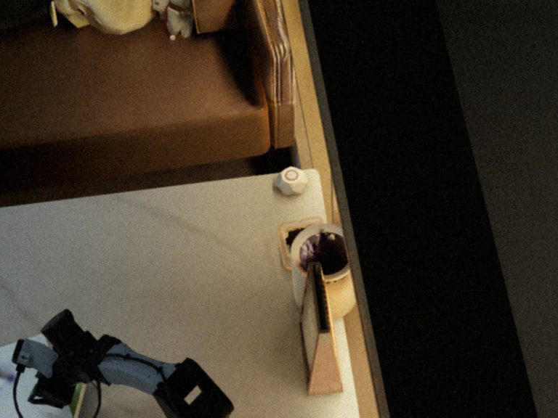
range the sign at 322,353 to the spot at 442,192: 0.39 m.
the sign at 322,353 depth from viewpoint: 3.68 m.
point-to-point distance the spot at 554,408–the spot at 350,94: 1.26 m.
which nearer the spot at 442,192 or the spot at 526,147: The spot at 442,192.
